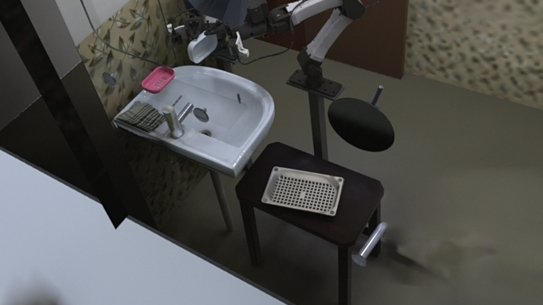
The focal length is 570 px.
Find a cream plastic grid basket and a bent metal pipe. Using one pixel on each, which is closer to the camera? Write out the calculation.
Cream plastic grid basket: at (284, 188), depth: about 218.6 cm
Bent metal pipe: at (381, 226), depth: about 188.1 cm
Comparison: 188.1 < 218.6
Answer: bent metal pipe
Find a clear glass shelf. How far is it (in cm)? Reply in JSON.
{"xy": [182, 100], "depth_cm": 185.2}
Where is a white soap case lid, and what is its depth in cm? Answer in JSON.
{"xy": [207, 45], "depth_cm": 195.9}
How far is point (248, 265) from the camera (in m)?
2.549
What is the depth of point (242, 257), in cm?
258.2
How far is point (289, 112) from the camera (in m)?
3.182
